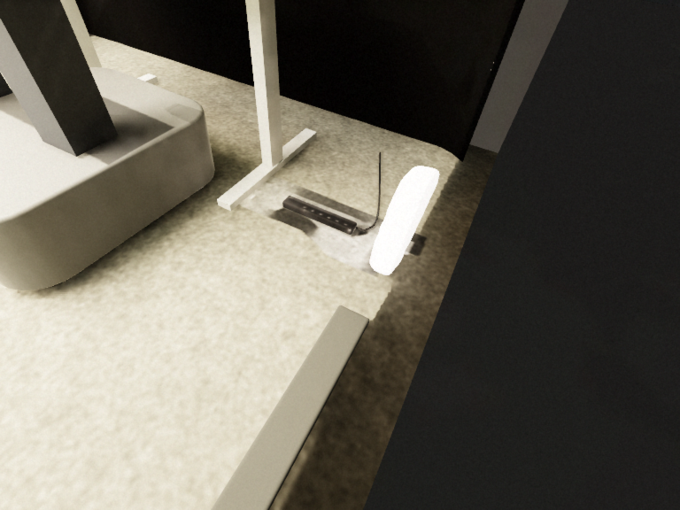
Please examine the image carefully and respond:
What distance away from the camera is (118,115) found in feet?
3.841

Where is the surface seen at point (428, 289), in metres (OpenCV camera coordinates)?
(0.291, 0.112, 1.161)

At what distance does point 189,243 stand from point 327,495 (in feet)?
2.837

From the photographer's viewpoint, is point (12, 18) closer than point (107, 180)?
Yes

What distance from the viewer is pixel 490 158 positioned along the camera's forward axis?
1.722 metres

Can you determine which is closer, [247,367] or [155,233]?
[247,367]

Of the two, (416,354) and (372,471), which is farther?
(416,354)

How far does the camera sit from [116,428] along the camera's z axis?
823mm

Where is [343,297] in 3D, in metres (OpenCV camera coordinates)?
(0.013, 0.132, 1.115)

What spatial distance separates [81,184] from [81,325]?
0.387 metres

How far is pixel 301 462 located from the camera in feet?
2.638

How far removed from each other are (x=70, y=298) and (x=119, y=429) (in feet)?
1.478

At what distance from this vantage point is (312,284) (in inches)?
44.81

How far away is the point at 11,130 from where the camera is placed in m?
1.071

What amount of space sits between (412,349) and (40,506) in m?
0.897

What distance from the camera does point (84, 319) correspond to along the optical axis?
39.35 inches

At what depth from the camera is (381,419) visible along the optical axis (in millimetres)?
879
